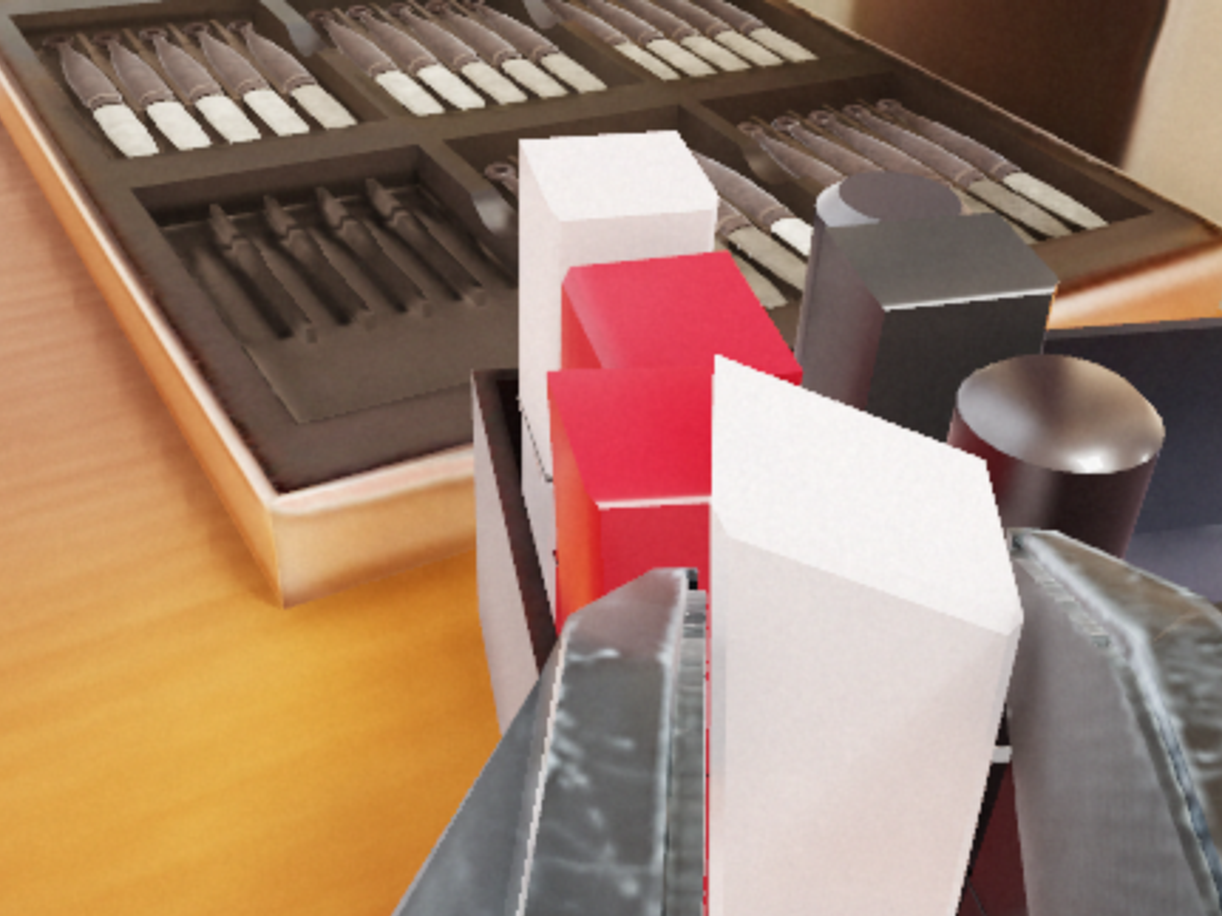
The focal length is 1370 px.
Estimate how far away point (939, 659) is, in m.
0.091
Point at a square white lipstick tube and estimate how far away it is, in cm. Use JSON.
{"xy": [806, 747], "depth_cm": 9.6}
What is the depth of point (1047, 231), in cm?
31.7
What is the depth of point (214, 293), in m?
0.268
